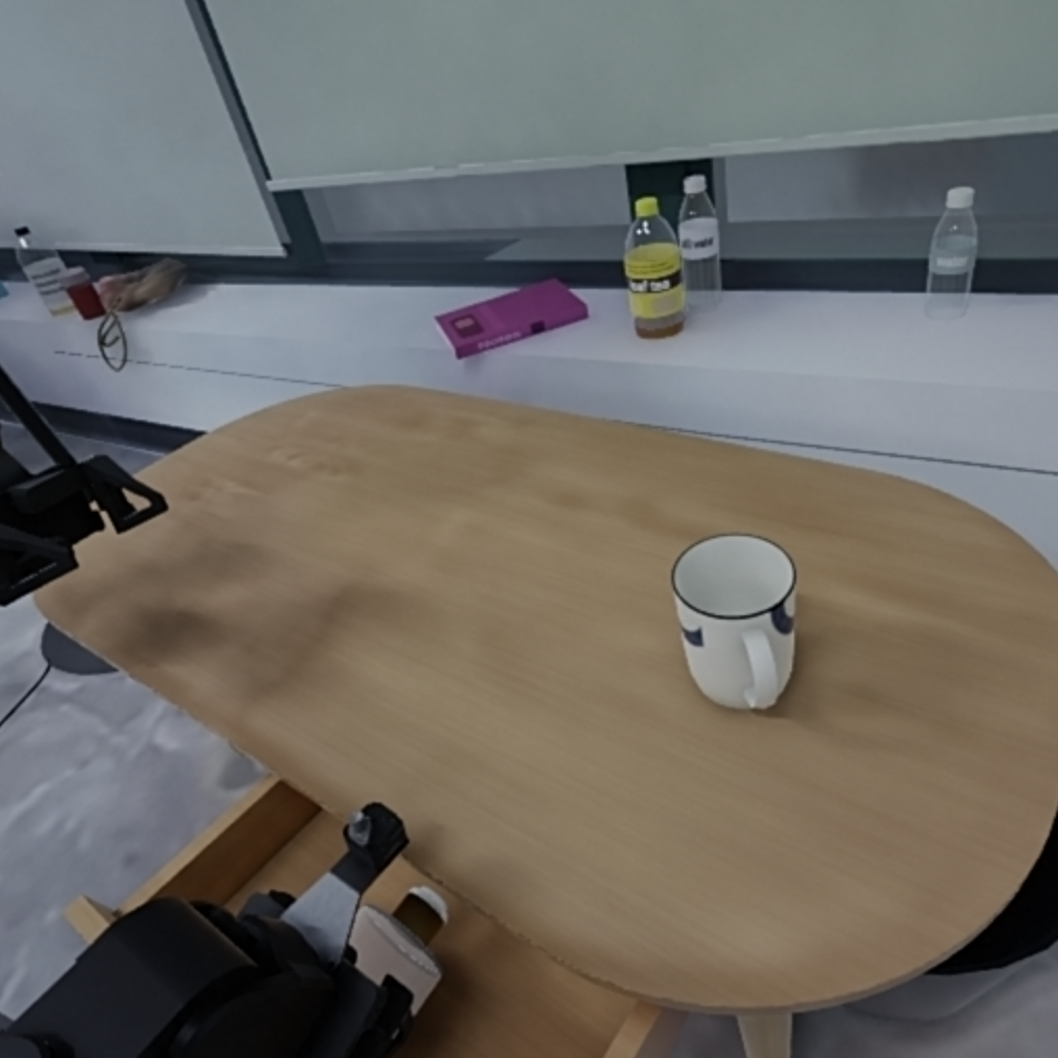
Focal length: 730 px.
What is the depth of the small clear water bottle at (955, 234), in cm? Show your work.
Actual size ≈ 17.1 cm
Opposite edges: (943, 319), (962, 187)
Apparent size = √((962 − 943)² + (319 − 187)²) = 133 px
Depth = focal length × actual size ÷ apparent size = 730 × 17.1 ÷ 133 = 93.9 cm
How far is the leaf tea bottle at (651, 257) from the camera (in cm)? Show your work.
Actual size ≈ 20.5 cm
Opposite edges: (644, 197), (662, 338)
Apparent size = √((662 − 644)² + (338 − 197)²) = 142 px
Depth = focal length × actual size ÷ apparent size = 730 × 20.5 ÷ 142 = 105.4 cm
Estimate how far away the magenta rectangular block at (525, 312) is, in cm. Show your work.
Actual size ≈ 25.2 cm
Opposite edges: (442, 339), (577, 296)
Apparent size = √((577 − 442)² + (339 − 296)²) = 142 px
Depth = focal length × actual size ÷ apparent size = 730 × 25.2 ÷ 142 = 129.5 cm
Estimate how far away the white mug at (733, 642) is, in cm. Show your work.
Actual size ≈ 11.8 cm
Opposite edges: (733, 534), (733, 706)
Apparent size = 706 − 534 = 172 px
Depth = focal length × actual size ÷ apparent size = 730 × 11.8 ÷ 172 = 50.1 cm
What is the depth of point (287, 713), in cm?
57.9
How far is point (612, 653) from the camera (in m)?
0.571
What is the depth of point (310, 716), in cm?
57.3
